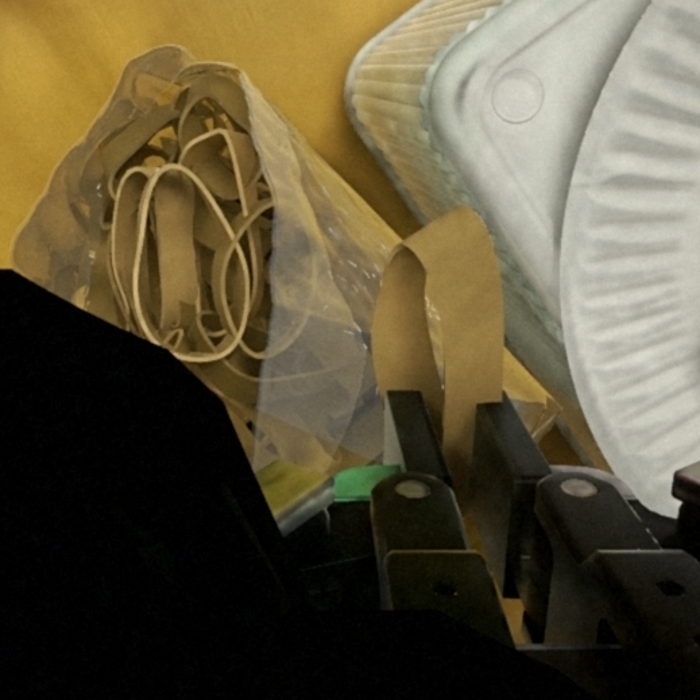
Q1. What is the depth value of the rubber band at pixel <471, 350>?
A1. 160 millimeters

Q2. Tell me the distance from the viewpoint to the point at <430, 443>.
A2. 147 millimeters

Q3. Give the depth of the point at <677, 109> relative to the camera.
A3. 210 millimeters

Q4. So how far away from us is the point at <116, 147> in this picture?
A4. 252 millimeters

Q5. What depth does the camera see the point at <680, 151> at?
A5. 216 millimeters

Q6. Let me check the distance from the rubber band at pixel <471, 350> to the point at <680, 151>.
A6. 93 millimeters

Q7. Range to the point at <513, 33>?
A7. 212 millimeters

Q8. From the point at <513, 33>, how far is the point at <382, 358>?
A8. 92 millimeters

